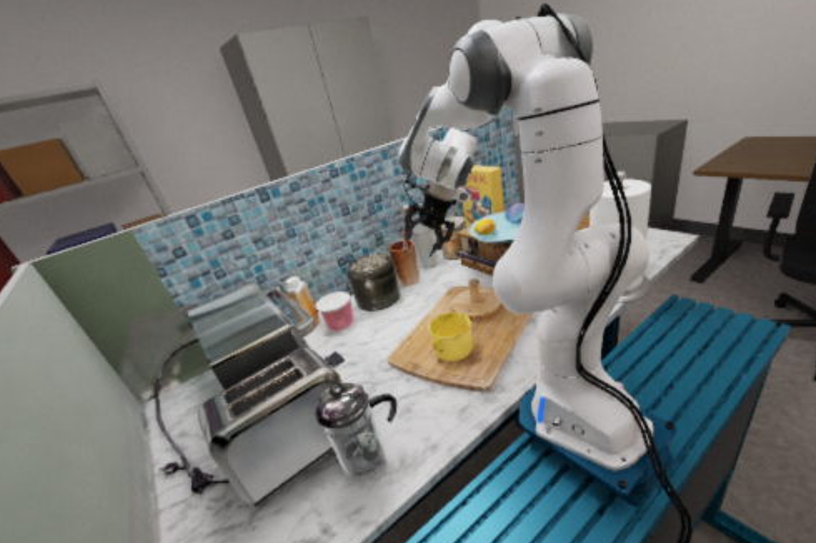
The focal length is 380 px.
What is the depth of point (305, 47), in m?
2.410
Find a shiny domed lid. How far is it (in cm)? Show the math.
Location: (342, 410)
Endpoints: (321, 425), (361, 385)
Size in the image = √((361 - 321)² + (425 - 385)²) = 57 px
Actual size ≈ 9.8 cm
Depth = focal length × actual size / size in the image = 380 × 9.8 / 57 = 65.3 cm
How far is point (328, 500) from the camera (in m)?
0.733
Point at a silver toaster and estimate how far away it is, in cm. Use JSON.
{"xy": [250, 422], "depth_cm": 68.9}
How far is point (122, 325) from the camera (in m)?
1.032
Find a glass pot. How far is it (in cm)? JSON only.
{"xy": [358, 445], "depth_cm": 70.7}
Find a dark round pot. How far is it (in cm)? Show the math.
Location: (368, 295)
Endpoints: (351, 288), (397, 278)
Size in the image = √((397 - 351)² + (288 - 278)²) = 47 px
Actual size ≈ 15.5 cm
Depth = focal length × actual size / size in the image = 380 × 15.5 / 47 = 125.3 cm
